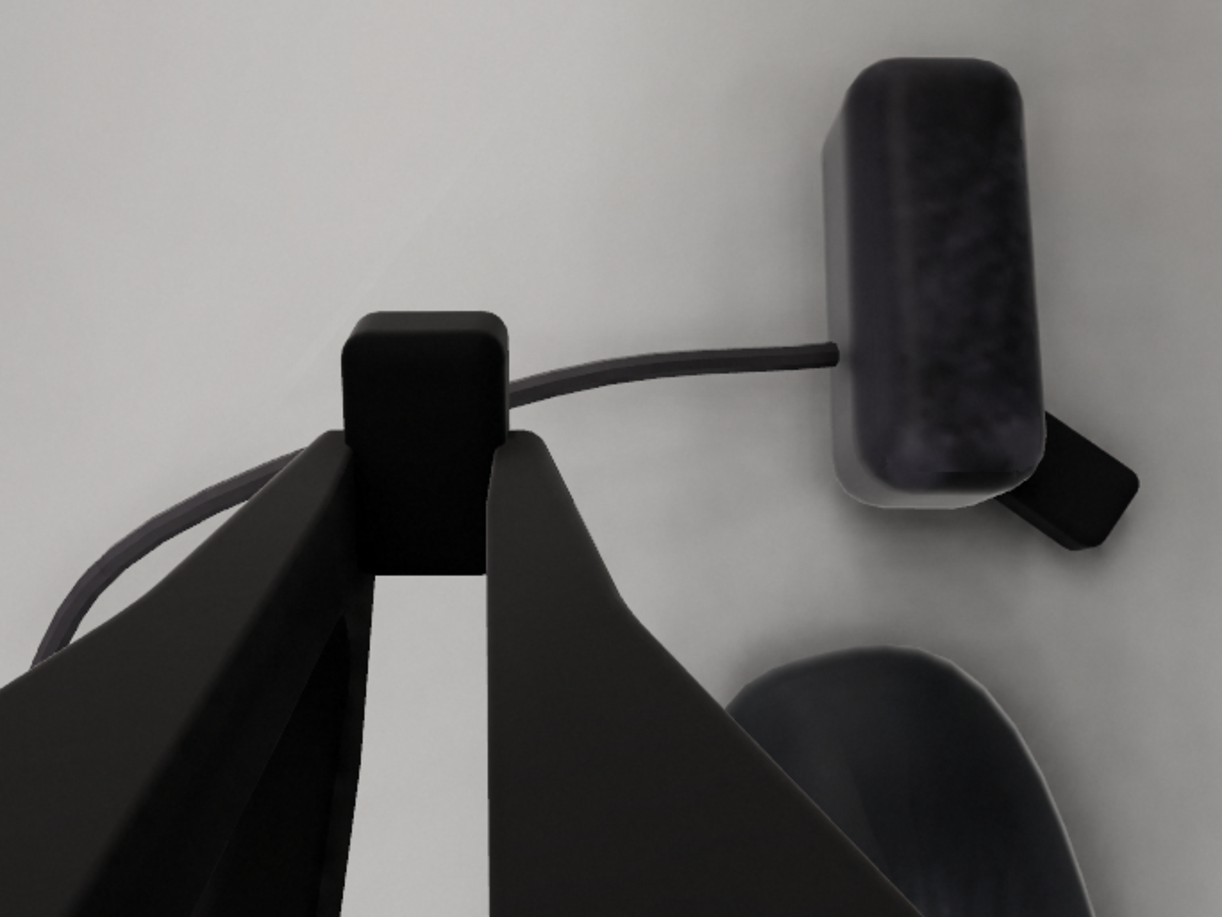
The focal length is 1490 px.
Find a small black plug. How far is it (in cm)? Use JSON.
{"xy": [397, 406], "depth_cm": 10.7}
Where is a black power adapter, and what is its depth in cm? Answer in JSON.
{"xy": [962, 412], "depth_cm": 22.5}
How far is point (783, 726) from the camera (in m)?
0.234
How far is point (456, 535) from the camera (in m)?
0.110
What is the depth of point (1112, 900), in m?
0.249
